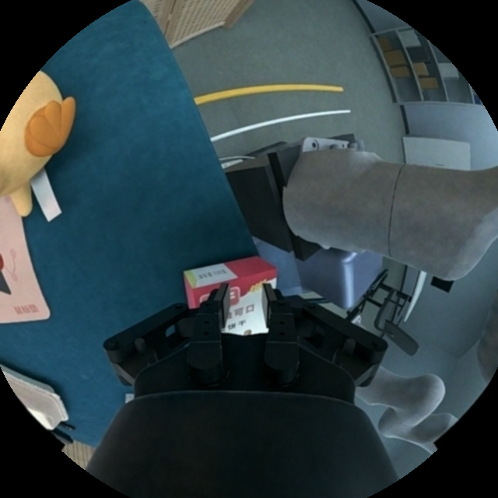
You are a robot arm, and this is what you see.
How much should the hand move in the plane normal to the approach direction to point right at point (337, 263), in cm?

right: 19.2 centimeters, down: 3.1 centimeters

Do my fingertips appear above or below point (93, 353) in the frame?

above

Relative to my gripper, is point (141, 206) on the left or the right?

left

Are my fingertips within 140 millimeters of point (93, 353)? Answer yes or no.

no

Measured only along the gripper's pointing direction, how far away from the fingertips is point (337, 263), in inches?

8.6 inches

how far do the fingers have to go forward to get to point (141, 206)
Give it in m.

0.036 meters

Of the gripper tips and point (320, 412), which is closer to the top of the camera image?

the gripper tips

